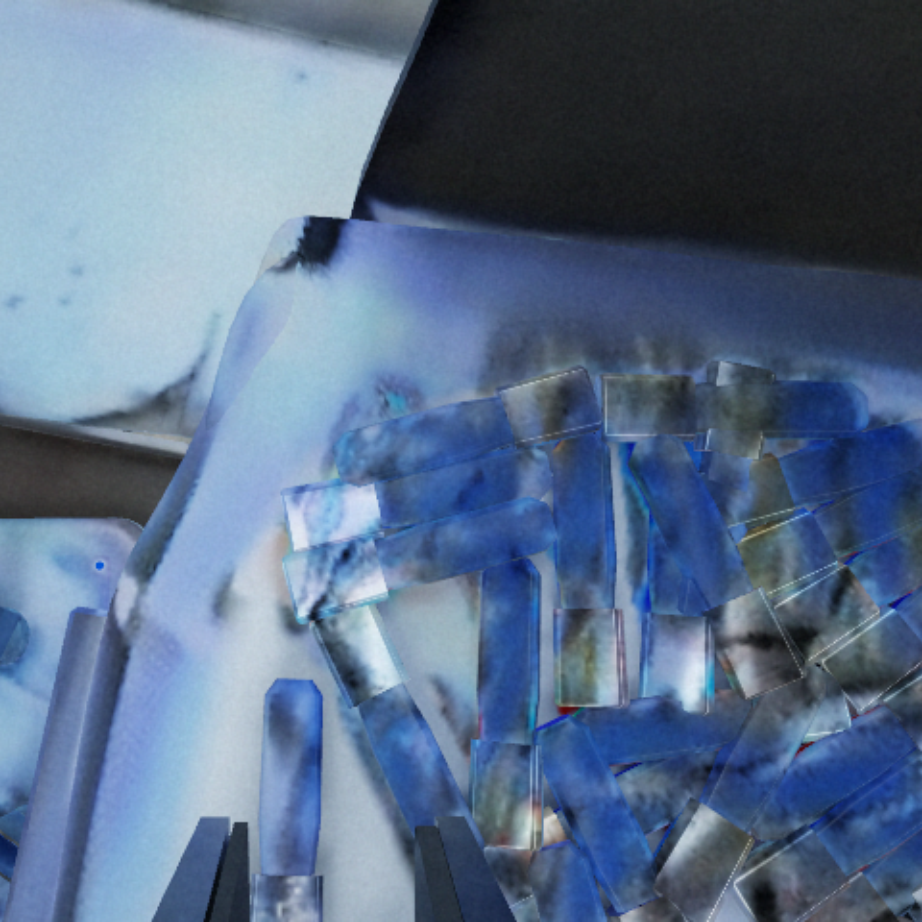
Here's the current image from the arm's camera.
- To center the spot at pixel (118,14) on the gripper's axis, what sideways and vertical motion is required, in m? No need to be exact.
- It's 0.08 m to the left and 0.22 m up in the gripper's frame.
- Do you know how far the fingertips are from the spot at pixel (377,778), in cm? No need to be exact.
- It's 5 cm.
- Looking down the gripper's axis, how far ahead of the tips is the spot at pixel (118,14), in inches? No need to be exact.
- 10 in.
